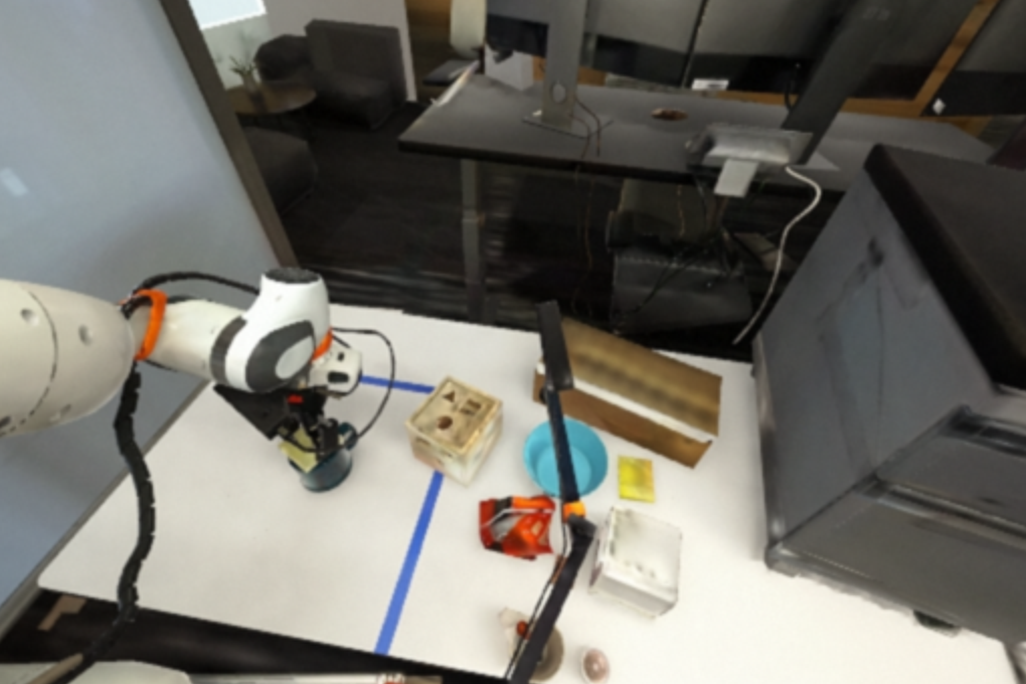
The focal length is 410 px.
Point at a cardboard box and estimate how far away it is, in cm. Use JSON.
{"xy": [662, 405], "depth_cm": 87.9}
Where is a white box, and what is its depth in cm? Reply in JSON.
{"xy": [626, 556], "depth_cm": 66.3}
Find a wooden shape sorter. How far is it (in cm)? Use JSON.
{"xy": [463, 427], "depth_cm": 81.6}
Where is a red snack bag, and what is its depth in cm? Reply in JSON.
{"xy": [514, 538], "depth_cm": 74.5}
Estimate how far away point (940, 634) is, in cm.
73.2
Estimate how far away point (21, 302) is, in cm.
26.7
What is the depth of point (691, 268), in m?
1.861
